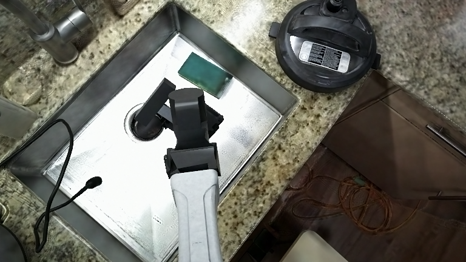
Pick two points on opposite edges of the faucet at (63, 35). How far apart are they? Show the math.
Real size ≈ 10.6 cm
Edge pixels: (43, 48), (90, 19)
Size in pixels = √((90 − 43)² + (48 − 19)²) = 55 px
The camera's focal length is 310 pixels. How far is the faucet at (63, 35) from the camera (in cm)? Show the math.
Depth = focal length × real size ÷ size in pixels = 310 × 10.6 ÷ 55 = 59.7 cm
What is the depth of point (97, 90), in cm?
73.6
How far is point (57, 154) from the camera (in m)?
0.776
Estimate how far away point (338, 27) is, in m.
0.622
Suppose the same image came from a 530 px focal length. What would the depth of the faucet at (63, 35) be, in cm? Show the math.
Depth = focal length × real size ÷ size in pixels = 530 × 10.6 ÷ 55 = 102.1 cm
